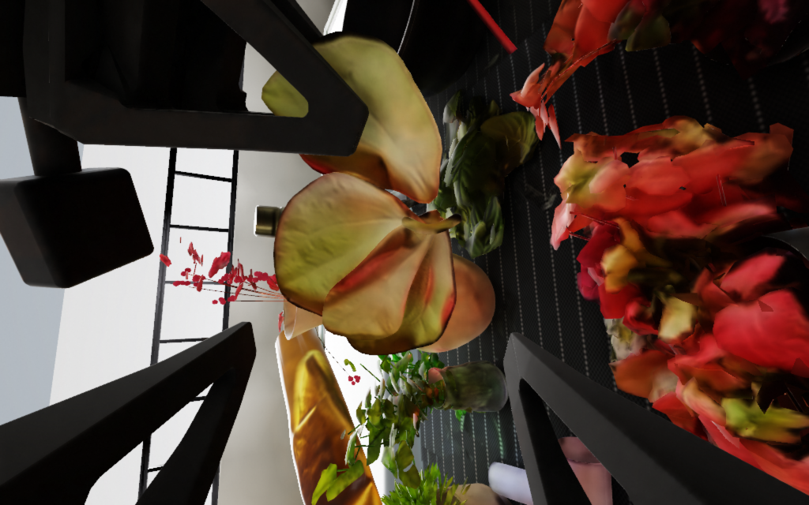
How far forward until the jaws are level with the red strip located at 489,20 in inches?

10 in.

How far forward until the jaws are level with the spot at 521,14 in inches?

13 in.

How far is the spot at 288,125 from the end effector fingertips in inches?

3 in.

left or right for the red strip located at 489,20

Right.

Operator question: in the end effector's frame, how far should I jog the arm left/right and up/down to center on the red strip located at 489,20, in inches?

Right 3 in / up 5 in.

